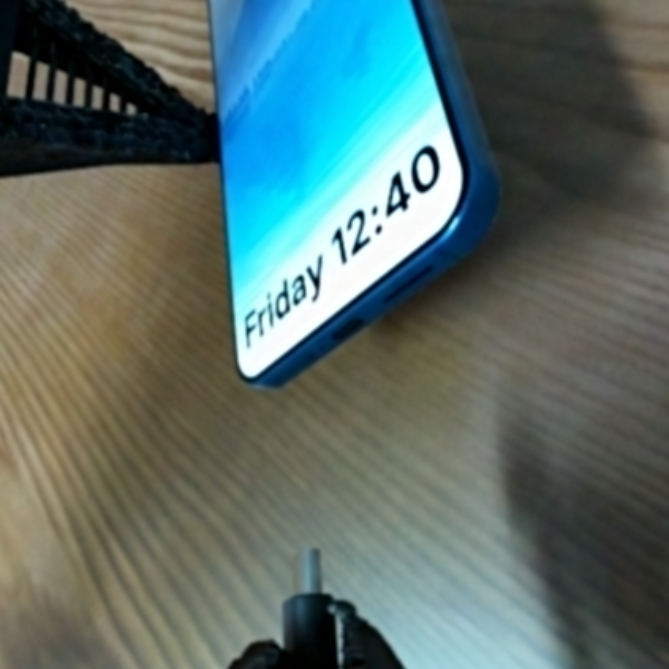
<question>Which is at less depth: pixel (x=238, y=59) or the blue phone at (x=337, y=87)?
A: the blue phone at (x=337, y=87) B: pixel (x=238, y=59)</question>
<answer>A</answer>
<question>From the viewpoint of this shot, is pixel (x=554, y=329) under 30 cm away?
A: No B: Yes</question>
<answer>B</answer>
<question>How far does the camera sit from pixel (x=421, y=389)?
A: 3.7 cm B: 15.8 cm C: 7.7 cm</question>
<answer>B</answer>
<question>Tell me how far it is between the blue phone at (x=337, y=87) and pixel (x=238, y=59).
A: 20.8 cm B: 6.1 cm C: 11.3 cm D: 38.2 cm</question>
<answer>B</answer>
